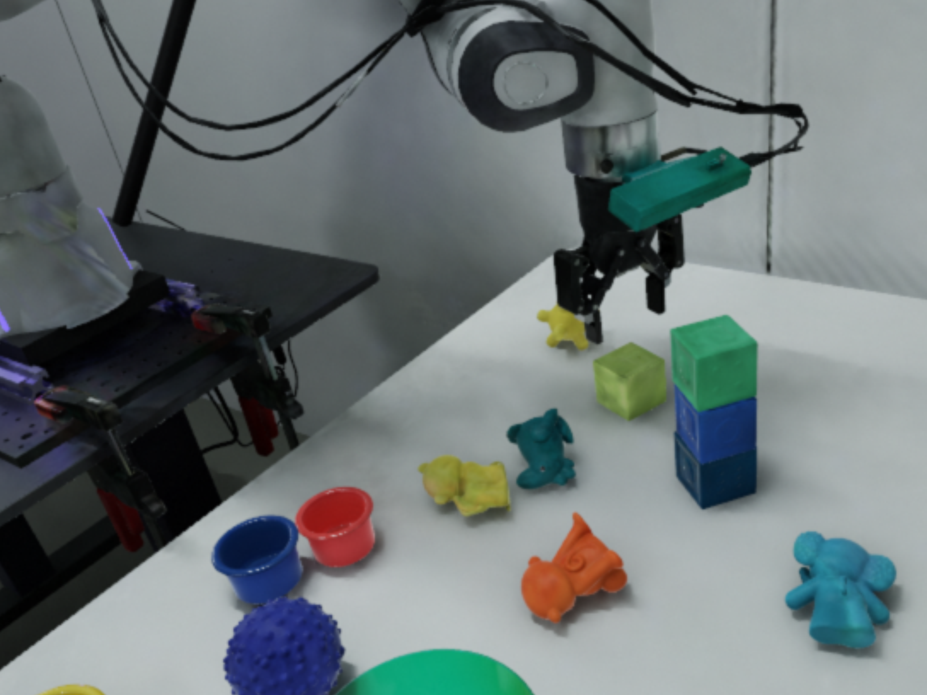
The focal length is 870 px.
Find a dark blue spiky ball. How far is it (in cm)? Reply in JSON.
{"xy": [261, 665], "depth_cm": 60.0}
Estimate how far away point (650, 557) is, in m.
0.739
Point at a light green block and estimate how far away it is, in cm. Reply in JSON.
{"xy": [629, 387], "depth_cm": 88.7}
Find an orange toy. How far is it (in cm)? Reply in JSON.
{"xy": [590, 562], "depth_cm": 69.2}
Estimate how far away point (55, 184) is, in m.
0.857
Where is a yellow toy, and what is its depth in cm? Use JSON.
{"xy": [443, 481], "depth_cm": 81.0}
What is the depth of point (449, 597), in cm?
73.0
